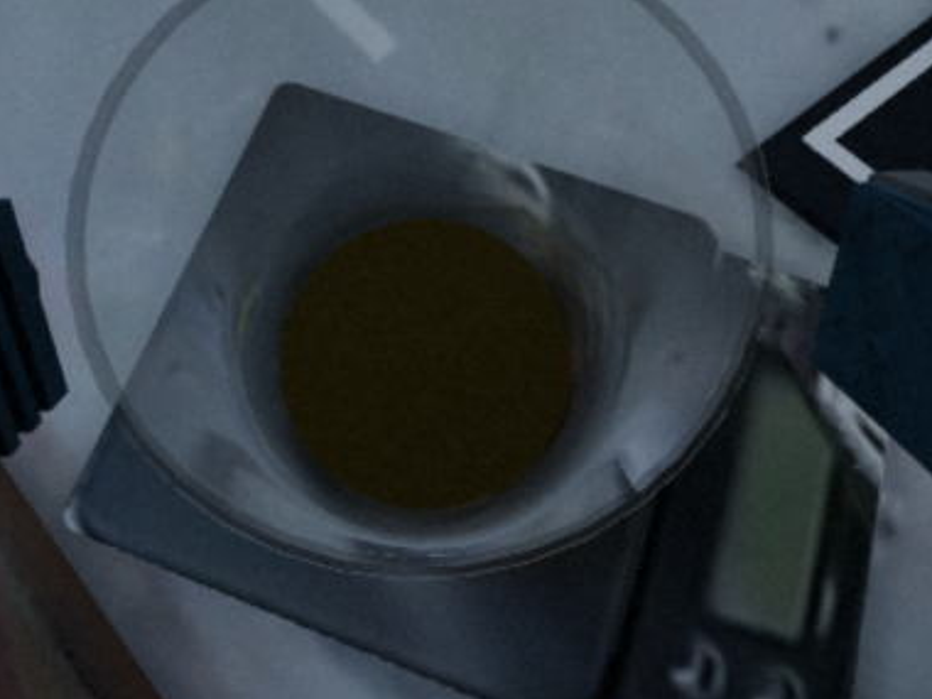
Question: Which one's closer to my fingers, the small glass seen at column 442, row 332 or pixel column 13, row 501?
Answer: the small glass seen at column 442, row 332

Question: i need the depth for pixel column 631, row 592
Report lengths in mm.
Answer: 156 mm

Question: Gripper needs to face pixel column 631, row 592. What's the shift across and up/down in mm?
Answer: right by 50 mm, down by 103 mm

